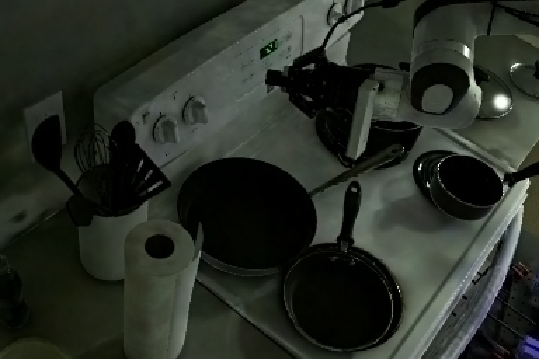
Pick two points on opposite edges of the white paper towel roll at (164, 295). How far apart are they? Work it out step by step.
Actual size ≈ 9.4 cm
Endpoints: (123, 292), (190, 297)
Size in pixels = √((190 - 123)² + (297 - 292)²) = 67 px
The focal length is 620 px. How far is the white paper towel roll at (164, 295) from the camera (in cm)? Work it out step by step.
Depth = focal length × actual size / size in pixels = 620 × 9.4 / 67 = 87.0 cm
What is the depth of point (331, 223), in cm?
127.8
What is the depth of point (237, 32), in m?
1.148
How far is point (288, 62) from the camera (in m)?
1.304
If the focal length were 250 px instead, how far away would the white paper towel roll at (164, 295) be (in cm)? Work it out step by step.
Depth = focal length × actual size / size in pixels = 250 × 9.4 / 67 = 35.1 cm
